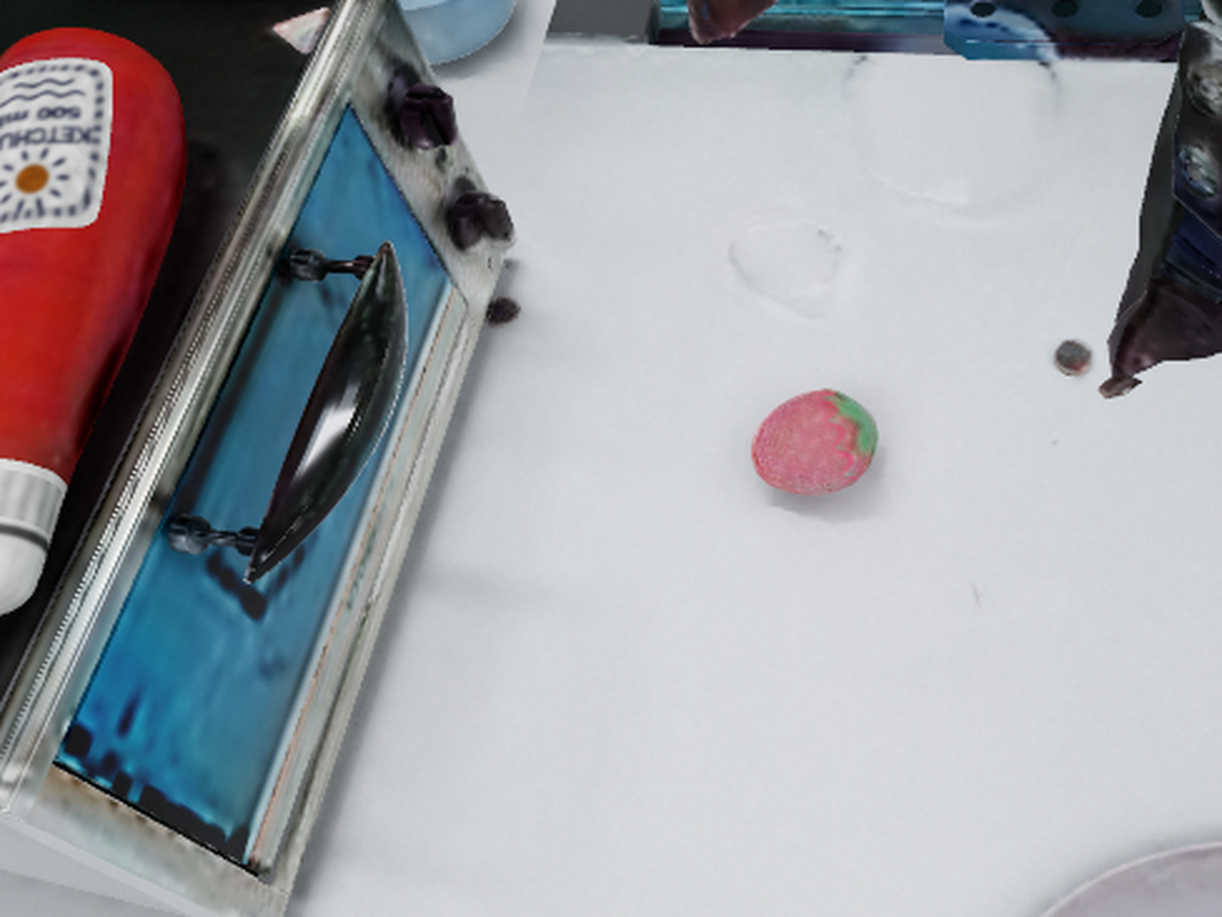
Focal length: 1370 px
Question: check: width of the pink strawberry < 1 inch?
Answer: nope

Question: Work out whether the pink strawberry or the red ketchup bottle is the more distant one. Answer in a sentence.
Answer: From the camera's viewpoint, the farther of the pink strawberry and the red ketchup bottle is the pink strawberry.

